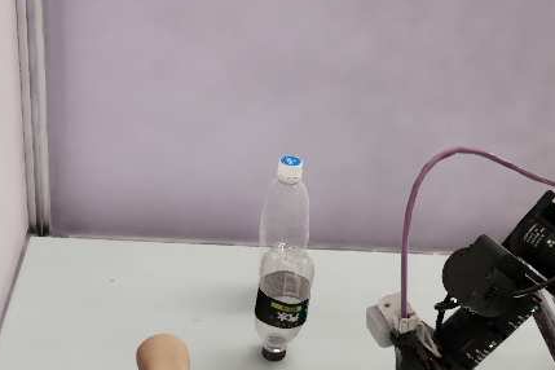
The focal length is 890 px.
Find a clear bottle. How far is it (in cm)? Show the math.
Position in the image: (290, 267)
Edge pixels: (257, 294), (309, 303)
Size in pixels = sqrt((309 - 257)**2 + (303 - 294)**2) = 53 px
Physical size ~ 6.1 cm
Distance from the camera = focal length * physical size / size in pixels = 890 * 6.1 / 53 = 102.4 cm
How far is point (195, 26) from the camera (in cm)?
119.0
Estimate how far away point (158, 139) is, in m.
1.274
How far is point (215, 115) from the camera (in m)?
1.262
